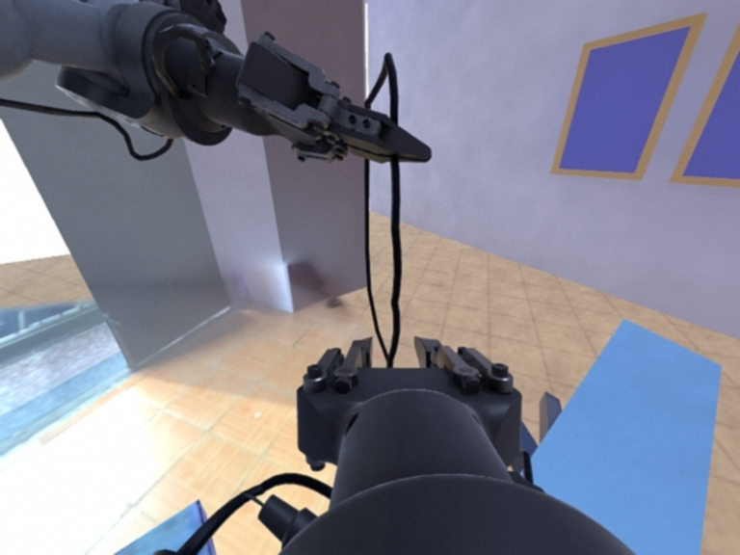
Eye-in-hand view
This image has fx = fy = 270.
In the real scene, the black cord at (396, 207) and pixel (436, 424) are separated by 6in, point to point.
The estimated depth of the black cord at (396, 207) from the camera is 7in.
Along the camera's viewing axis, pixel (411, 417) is 3in out.
